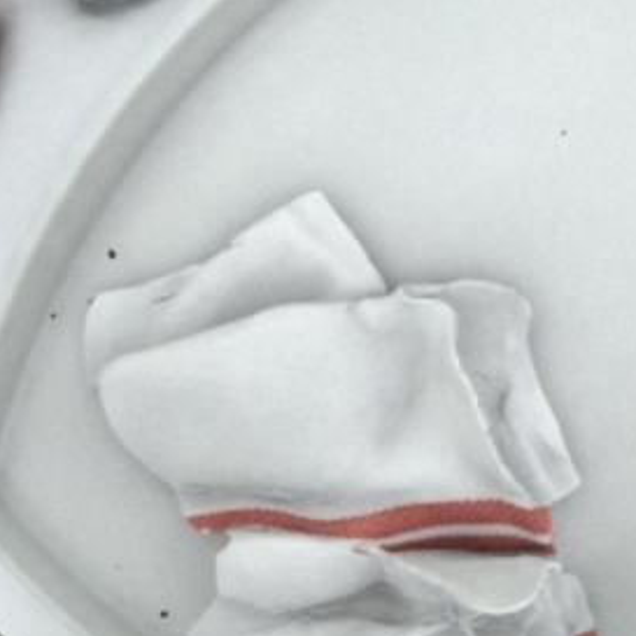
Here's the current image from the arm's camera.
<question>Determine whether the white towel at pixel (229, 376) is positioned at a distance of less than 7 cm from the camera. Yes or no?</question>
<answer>no</answer>
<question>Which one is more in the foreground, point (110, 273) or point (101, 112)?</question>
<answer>Point (101, 112) is closer to the camera.</answer>
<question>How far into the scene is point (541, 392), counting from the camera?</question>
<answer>Roughly 13.4 cm from the viewpoint.</answer>
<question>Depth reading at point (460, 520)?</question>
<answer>Approximately 13.0 cm.</answer>
